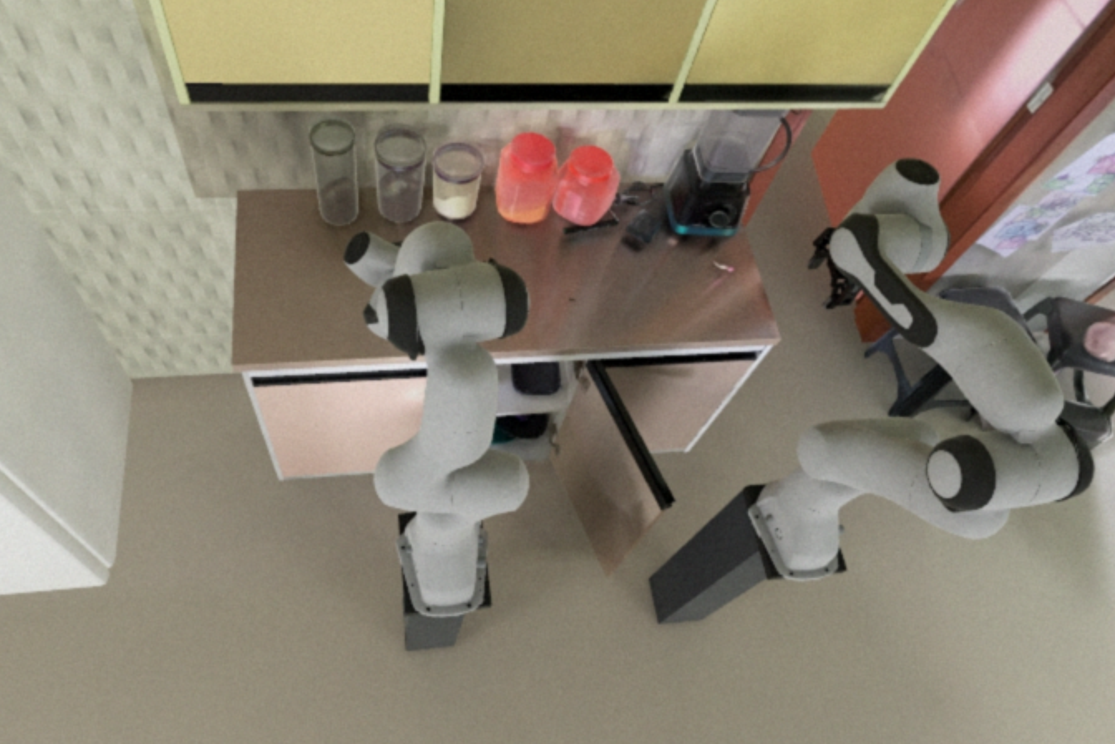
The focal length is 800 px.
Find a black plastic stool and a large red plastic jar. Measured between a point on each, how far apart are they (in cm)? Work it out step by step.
Black plastic stool: pixel (906, 401), depth ≈ 278.2 cm
Large red plastic jar: pixel (516, 190), depth ≈ 186.5 cm
Gap across the image ≈ 147.1 cm
Depth gap = 278.2 - 186.5 = 91.7 cm
Total distance = sqrt(gap across the image^2 + depth gap^2) = sqrt(147.1^2 + 91.7^2) = 173.3 cm
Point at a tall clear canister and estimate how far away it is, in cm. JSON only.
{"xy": [339, 205], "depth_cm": 185.4}
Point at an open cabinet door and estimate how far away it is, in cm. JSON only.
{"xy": [609, 518], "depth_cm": 210.9}
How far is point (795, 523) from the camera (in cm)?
163.1
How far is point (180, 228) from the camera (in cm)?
203.0
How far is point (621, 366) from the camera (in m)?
1.955
